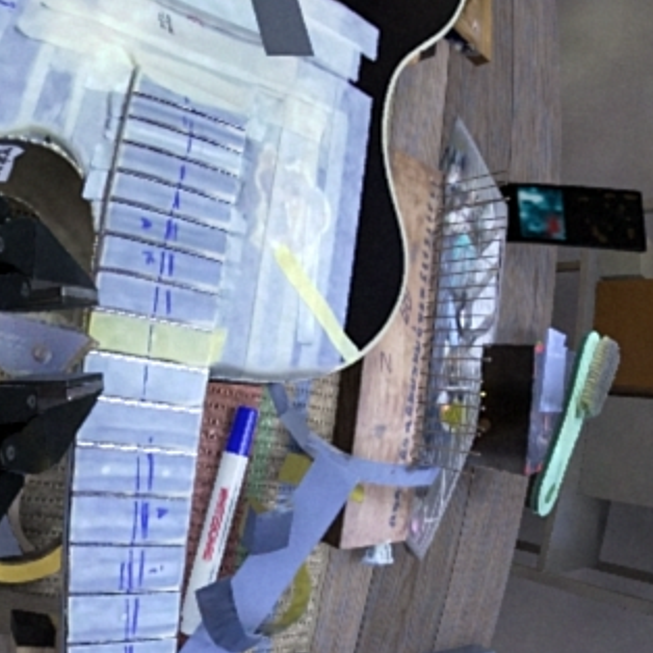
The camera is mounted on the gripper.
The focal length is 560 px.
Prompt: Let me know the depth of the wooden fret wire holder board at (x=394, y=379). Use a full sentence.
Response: In camera coordinates, the wooden fret wire holder board at (x=394, y=379) has a depth of 40.7cm.

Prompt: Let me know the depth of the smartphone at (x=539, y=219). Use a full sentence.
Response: In camera coordinates, the smartphone at (x=539, y=219) has a depth of 52.1cm.

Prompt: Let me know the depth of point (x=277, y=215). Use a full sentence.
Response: In camera coordinates, point (x=277, y=215) has a depth of 25.7cm.

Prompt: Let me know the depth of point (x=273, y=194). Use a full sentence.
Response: In camera coordinates, point (x=273, y=194) has a depth of 25.6cm.

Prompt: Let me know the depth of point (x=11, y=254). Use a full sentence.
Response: In camera coordinates, point (x=11, y=254) has a depth of 11.3cm.

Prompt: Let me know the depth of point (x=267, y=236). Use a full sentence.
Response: In camera coordinates, point (x=267, y=236) has a depth of 25.4cm.

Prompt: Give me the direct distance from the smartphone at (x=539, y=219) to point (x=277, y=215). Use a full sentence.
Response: The distance from the smartphone at (x=539, y=219) to point (x=277, y=215) is 35.5cm.

